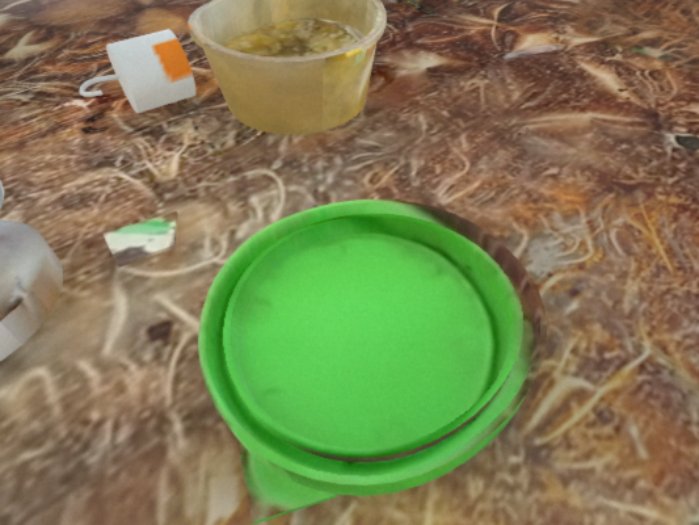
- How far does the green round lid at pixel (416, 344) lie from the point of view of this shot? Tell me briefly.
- About 11.0 centimetres.
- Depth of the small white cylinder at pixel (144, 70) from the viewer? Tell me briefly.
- Looks like 17.3 centimetres.
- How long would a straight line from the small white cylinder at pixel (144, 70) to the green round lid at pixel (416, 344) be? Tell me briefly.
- approx 14.4 centimetres
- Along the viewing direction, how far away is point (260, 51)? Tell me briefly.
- Close to 18.5 centimetres.
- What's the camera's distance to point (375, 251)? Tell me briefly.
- 12.9 centimetres or so.
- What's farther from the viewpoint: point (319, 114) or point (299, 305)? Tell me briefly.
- Point (319, 114), by depth.
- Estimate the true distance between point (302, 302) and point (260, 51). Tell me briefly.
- Somewhere around 11.8 centimetres.
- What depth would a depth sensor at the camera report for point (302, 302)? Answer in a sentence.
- It's roughly 11.9 centimetres from the lens.
